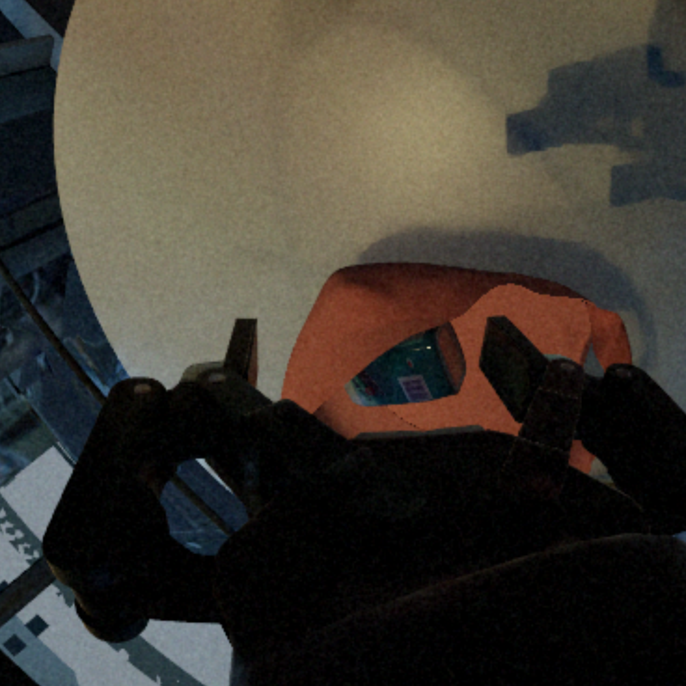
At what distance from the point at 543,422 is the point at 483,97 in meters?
0.213

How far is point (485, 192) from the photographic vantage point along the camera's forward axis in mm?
268

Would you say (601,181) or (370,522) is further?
(601,181)

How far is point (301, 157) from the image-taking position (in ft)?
1.023

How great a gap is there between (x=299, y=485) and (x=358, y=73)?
26.1 centimetres

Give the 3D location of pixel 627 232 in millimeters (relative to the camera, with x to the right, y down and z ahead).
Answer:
(174, -58, 238)

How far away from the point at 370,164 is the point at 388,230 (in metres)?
0.048

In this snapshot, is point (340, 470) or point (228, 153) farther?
point (228, 153)

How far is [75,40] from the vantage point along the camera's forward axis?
0.335 m

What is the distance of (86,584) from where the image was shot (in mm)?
59

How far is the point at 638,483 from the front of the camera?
0.331 ft

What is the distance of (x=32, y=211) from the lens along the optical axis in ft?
4.306

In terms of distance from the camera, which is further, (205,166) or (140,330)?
(140,330)

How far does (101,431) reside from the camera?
88mm

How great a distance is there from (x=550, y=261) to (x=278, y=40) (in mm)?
235

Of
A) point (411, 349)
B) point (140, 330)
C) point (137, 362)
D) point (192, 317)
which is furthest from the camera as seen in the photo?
point (137, 362)

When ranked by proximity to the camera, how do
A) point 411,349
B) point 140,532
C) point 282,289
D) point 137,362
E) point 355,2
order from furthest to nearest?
point 137,362
point 282,289
point 411,349
point 355,2
point 140,532

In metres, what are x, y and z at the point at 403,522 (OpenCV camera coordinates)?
(0.010, 0.028, 0.068)

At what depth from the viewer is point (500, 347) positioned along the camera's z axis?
0.150m

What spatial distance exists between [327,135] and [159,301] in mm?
308

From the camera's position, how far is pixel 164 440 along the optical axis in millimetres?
107

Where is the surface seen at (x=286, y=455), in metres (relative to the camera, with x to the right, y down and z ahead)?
(-0.010, 0.021, 0.084)

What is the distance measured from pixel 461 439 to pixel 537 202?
0.689ft
